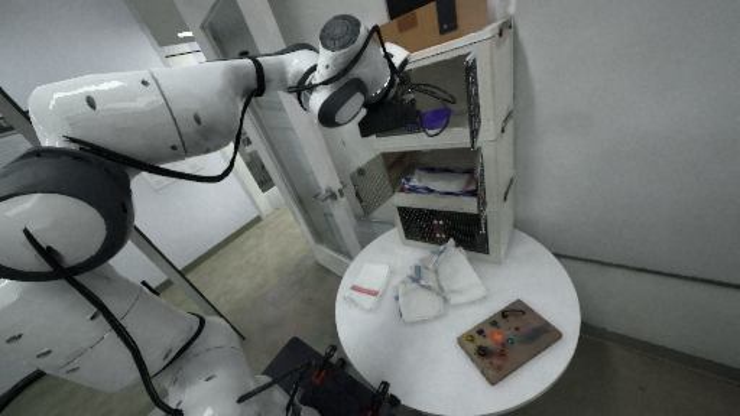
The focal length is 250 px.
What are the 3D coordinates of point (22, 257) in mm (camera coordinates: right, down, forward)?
(-280, 40, 198)

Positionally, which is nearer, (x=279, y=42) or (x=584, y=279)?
(x=279, y=42)

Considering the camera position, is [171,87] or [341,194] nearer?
[171,87]

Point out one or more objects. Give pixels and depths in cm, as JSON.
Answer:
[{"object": "board", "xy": [489, 341], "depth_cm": 75.8}, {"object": "white towel", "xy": [454, 262], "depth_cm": 97.6}]

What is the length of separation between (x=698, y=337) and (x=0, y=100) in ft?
10.214

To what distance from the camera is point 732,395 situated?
102.5 cm

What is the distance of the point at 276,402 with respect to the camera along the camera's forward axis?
1.567 ft

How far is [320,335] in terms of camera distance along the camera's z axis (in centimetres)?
183.0

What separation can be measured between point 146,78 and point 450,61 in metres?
0.955

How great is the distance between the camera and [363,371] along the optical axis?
0.814 meters

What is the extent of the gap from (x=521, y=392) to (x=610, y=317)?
0.950 meters

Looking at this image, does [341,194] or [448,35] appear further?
[341,194]

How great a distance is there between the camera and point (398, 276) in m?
1.111

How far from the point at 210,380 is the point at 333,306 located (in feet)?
5.764

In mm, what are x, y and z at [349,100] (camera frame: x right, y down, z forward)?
(-37, -192, 438)

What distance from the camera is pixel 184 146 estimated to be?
0.312 meters

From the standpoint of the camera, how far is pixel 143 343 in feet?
1.008

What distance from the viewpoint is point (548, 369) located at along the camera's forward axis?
67.6cm
